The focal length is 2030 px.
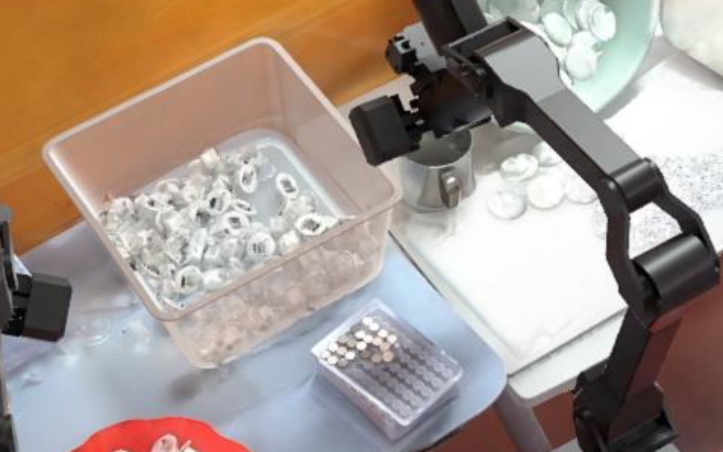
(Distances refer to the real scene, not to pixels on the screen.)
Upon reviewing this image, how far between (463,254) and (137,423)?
46.3cm

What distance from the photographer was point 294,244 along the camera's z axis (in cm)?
223.0

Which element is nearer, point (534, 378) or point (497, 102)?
point (497, 102)

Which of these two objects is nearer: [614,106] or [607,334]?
[607,334]

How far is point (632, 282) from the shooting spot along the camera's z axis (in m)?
1.75

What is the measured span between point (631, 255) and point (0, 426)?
0.94 m

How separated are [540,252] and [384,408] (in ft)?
1.10

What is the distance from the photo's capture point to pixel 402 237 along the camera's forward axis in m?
2.35

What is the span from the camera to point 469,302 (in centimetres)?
227.9

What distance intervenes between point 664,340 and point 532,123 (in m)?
0.23

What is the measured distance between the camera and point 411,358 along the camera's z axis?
212.2cm

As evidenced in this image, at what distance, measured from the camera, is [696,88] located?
8.141 ft

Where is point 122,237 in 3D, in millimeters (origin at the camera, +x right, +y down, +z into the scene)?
(-266, 13, 2250)

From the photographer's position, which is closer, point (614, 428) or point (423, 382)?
point (614, 428)

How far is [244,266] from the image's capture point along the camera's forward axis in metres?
2.25

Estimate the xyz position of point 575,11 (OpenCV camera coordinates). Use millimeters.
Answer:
(262, -263, 2485)

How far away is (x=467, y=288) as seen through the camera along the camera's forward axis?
7.519ft
